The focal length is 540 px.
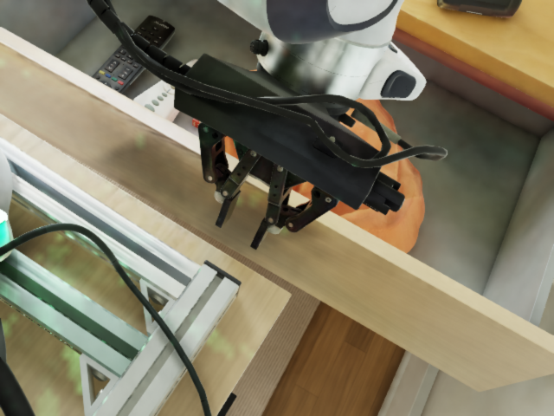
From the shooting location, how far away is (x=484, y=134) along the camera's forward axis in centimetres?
86.4

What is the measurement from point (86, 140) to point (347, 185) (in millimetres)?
465

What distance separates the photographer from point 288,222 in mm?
472

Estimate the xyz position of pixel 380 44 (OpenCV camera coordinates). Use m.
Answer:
(0.070, -0.111, 0.364)

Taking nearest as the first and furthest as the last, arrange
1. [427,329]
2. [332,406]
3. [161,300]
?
[161,300] < [427,329] < [332,406]

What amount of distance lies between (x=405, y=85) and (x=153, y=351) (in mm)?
290

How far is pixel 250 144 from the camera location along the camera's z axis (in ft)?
1.12

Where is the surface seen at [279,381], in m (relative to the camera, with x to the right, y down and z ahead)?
(0.005, 0.378, 1.167)

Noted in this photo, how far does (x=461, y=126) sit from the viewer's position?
86.5cm

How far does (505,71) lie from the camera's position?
632mm

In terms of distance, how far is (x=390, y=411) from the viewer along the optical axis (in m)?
1.13

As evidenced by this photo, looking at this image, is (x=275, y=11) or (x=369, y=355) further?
(x=369, y=355)

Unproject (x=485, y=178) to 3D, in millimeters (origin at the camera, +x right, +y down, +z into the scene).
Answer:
(322, -46, 828)

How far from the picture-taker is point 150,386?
42.4 cm

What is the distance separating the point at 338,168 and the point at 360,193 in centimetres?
2.0

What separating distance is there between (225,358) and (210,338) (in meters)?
0.02

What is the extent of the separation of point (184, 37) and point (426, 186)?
1.473 ft

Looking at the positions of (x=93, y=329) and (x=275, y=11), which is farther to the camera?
(x=93, y=329)

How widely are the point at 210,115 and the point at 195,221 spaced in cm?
39.4

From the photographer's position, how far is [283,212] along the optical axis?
479mm

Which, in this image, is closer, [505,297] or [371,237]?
[371,237]

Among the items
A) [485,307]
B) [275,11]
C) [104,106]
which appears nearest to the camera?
[275,11]

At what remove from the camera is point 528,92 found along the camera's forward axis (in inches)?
25.12
